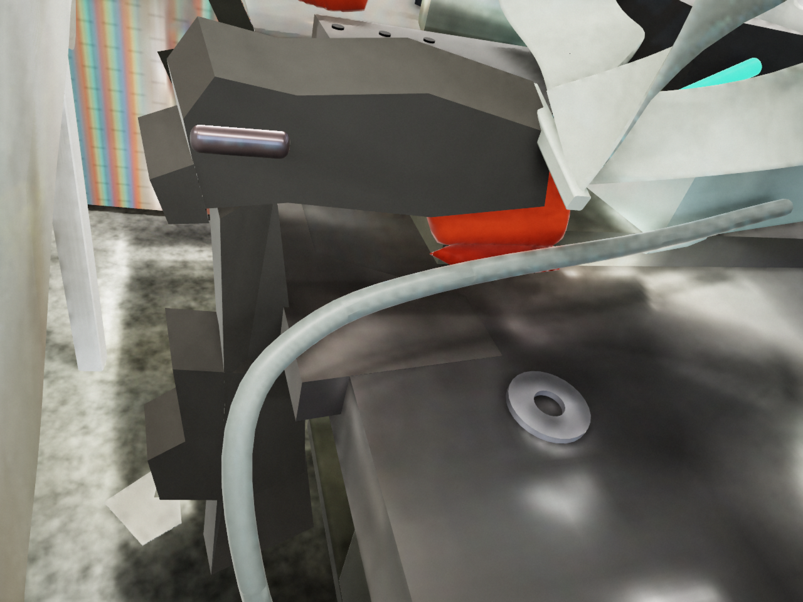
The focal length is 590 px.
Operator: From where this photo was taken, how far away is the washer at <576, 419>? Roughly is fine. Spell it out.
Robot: Fourteen centimetres
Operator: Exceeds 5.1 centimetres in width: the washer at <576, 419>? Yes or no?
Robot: No
